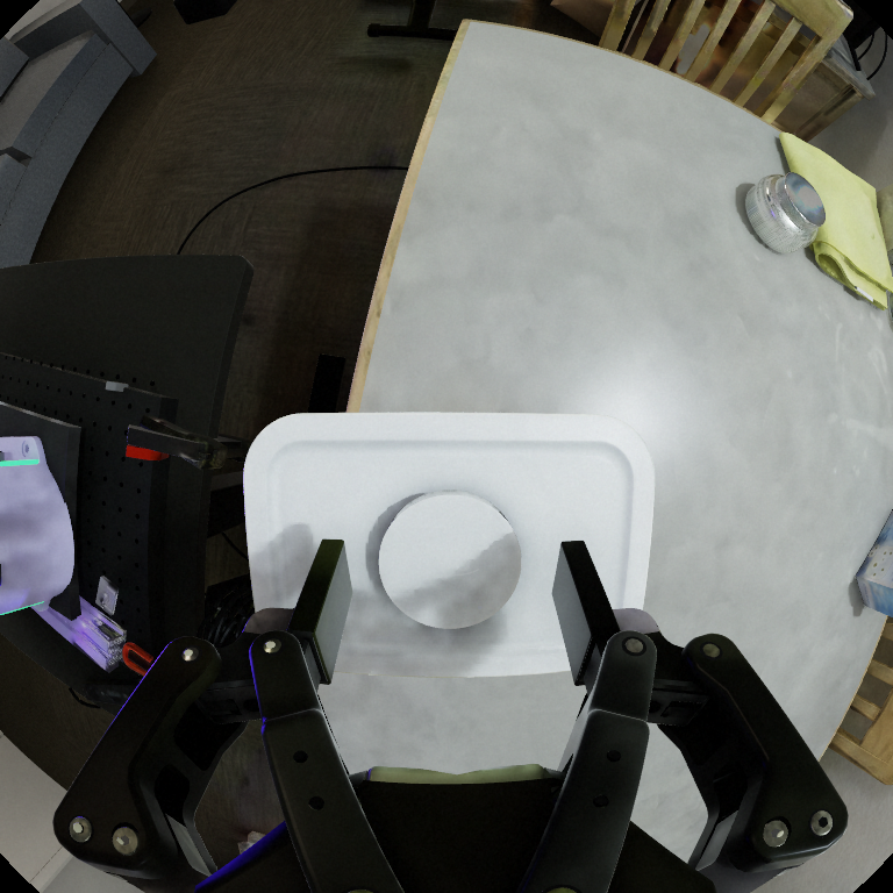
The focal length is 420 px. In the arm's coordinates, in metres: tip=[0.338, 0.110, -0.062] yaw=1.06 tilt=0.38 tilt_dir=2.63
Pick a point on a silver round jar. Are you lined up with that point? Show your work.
Silver round jar: at (777, 218)
Spot straight below the gripper: (450, 550)
Offset right in the image ~ 0.314 m
Offset up in the image ~ 0.249 m
Image right, in the arm's axes = (cos(yaw), sin(yaw)) = (cos(1.06), sin(1.06)) = (0.489, 0.872)
Image up, in the arm's axes = (-sin(yaw), cos(yaw)) = (-0.872, 0.489)
Move = offset right * image right + offset up * image up = 0.314 * (0.489, 0.872) + 0.249 * (-0.872, 0.489) = (-0.064, 0.396) m
Target = tip + move = (0.338, 0.110) + (-0.064, 0.396) = (0.274, 0.506) m
Distance to move = sqrt((-0.064)**2 + 0.396**2) = 0.401 m
Lined up (within 0.02 m)? 0.401 >= 0.02, so no
